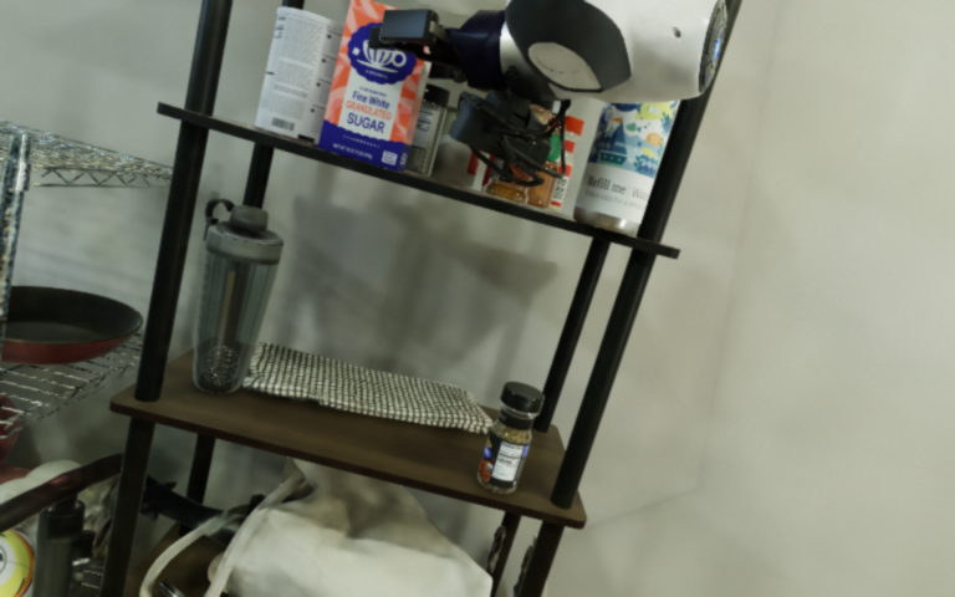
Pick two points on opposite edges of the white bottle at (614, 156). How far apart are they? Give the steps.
Real size ~ 7.5 cm
Edges: (590, 149), (657, 170)
Size in pixels = sqrt((657 - 590)**2 + (170 - 149)**2) = 70 px
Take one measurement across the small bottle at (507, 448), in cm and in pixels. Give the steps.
Real size ~ 5.1 cm
Edges: (487, 442), (526, 455)
Size in pixels = sqrt((526 - 487)**2 + (455 - 442)**2) = 41 px
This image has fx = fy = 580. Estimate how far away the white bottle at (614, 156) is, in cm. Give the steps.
Depth = focal length * real size / size in pixels = 580 * 7.5 / 70 = 62.1 cm
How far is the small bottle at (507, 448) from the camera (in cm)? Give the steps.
Depth = focal length * real size / size in pixels = 580 * 5.1 / 41 = 72.1 cm
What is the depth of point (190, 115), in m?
0.616
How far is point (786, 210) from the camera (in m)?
1.039
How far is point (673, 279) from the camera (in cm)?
106.1
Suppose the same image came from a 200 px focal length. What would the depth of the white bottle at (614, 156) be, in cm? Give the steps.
Depth = focal length * real size / size in pixels = 200 * 7.5 / 70 = 21.4 cm
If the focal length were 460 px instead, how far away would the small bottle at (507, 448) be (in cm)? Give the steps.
Depth = focal length * real size / size in pixels = 460 * 5.1 / 41 = 57.2 cm
